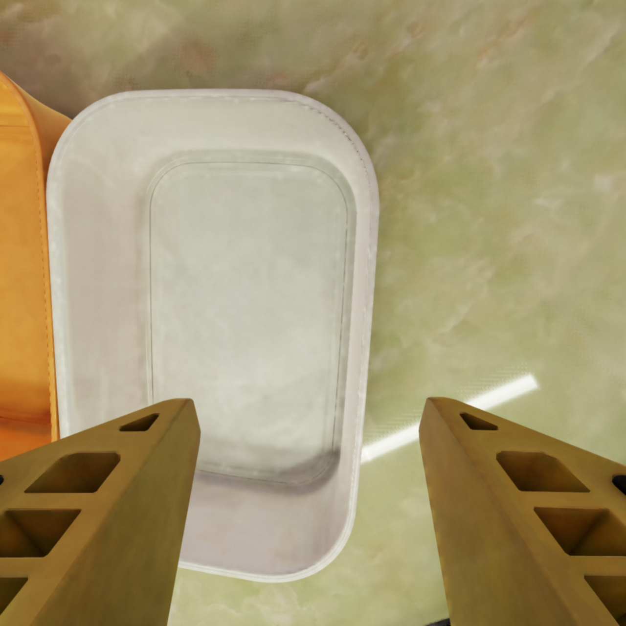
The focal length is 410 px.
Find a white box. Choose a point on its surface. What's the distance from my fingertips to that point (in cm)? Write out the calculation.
Where the fingertips would meet: pixel (311, 415), depth ≈ 9.3 cm
White box: pixel (232, 283), depth ≈ 26.0 cm
Ahead = object depth − fingertip depth = 26.0 − 9.3 = 16.7 cm
Right of the fingertips ≈ -5.1 cm
Down from the fingertips ≈ -4.2 cm
Distance = √(ahead² + right² + down²) = √(16.7² + (-5.1)² + (-4.2)²) = 18.0 cm
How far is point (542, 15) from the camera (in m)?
0.212
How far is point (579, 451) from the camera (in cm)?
6.9
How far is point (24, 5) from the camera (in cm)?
25.9
